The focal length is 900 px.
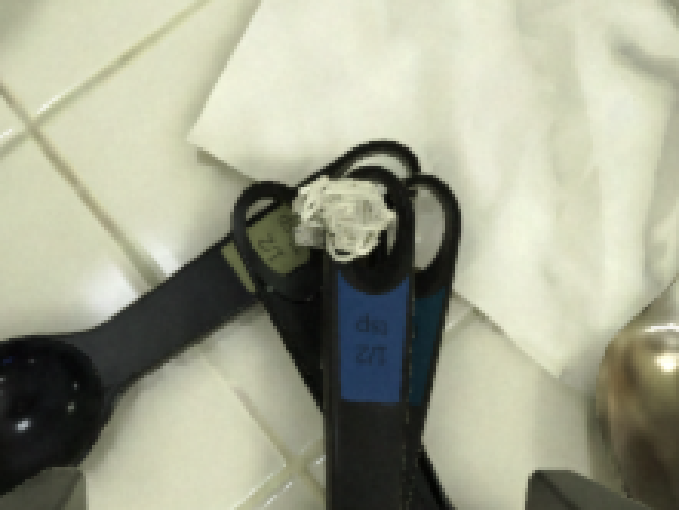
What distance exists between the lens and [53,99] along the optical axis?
232 millimetres

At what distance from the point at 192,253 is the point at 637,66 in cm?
12.6

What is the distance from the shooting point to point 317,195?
18.3cm

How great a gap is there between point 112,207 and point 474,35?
0.103 meters

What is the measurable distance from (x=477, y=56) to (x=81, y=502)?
17.5 centimetres

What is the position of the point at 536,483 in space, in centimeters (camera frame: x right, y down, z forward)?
(2.0, 2.4, 9.7)

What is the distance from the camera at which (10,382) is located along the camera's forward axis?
0.212 m

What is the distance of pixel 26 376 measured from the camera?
0.698 feet

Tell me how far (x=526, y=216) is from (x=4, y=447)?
141 mm

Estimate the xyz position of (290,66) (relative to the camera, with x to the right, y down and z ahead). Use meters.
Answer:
(-0.013, -0.049, 0.231)

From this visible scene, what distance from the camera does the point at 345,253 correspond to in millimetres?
206

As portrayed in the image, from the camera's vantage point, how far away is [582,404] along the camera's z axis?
230 millimetres

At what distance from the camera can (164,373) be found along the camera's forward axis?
0.220m

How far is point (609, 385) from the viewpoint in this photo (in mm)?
217

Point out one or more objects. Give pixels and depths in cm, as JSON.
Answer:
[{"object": "measuring spoons", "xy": [19, 410], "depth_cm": 21.3}, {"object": "metal spoon", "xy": [674, 425], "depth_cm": 22.5}]
